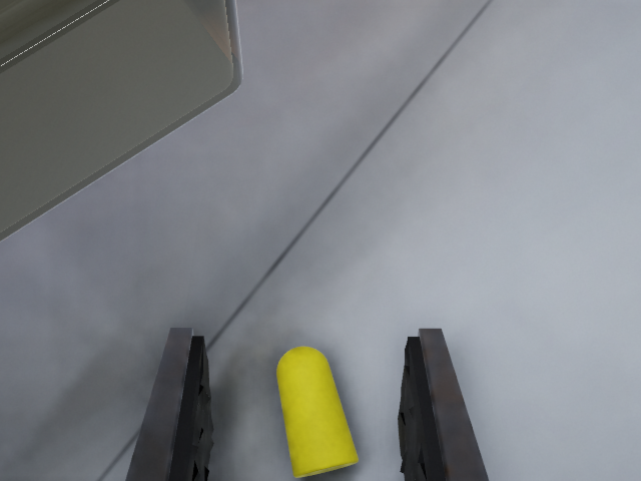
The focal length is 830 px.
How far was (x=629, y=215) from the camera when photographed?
7.01 inches

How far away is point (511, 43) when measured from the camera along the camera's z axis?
7.42 inches

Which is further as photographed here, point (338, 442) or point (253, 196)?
point (253, 196)

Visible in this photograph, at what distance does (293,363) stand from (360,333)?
1.8cm

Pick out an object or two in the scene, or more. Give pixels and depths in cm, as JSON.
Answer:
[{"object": "yellow foam earplug", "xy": [307, 412], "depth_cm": 15.4}]

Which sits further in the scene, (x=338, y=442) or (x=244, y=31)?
(x=244, y=31)

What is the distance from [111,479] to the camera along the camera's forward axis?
0.161 metres

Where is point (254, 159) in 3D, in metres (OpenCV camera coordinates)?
(-0.014, -0.018, 0.180)

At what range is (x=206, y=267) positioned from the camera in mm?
173

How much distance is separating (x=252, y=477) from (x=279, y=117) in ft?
0.251

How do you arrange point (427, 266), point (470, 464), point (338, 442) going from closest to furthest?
point (470, 464)
point (338, 442)
point (427, 266)

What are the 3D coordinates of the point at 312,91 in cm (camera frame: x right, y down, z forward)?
(-0.2, -3.3, 18.4)

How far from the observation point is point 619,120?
0.603 feet

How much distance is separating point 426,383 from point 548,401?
4.4 centimetres

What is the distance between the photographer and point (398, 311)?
17.1 cm

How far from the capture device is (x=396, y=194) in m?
0.178

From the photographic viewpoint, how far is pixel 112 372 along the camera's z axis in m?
0.167

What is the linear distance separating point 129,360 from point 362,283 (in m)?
0.050
